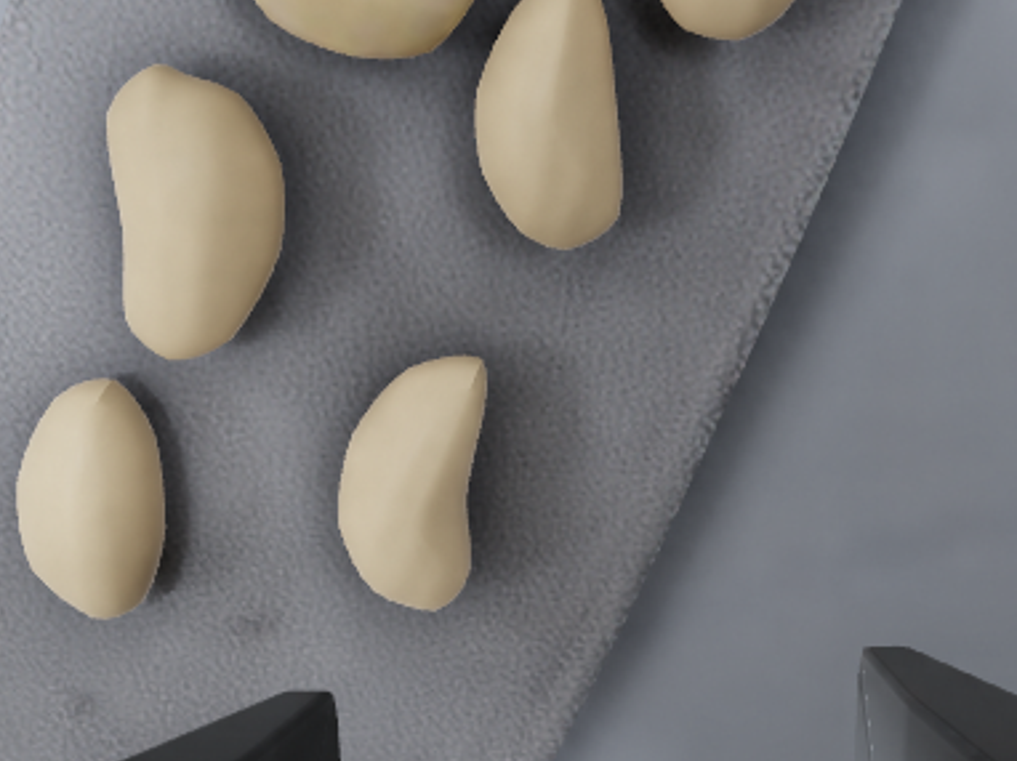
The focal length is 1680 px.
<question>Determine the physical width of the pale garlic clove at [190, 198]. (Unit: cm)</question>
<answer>I'd say 1.8 centimeters.</answer>
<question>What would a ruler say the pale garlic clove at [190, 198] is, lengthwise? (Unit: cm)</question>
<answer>around 3.1 centimeters</answer>
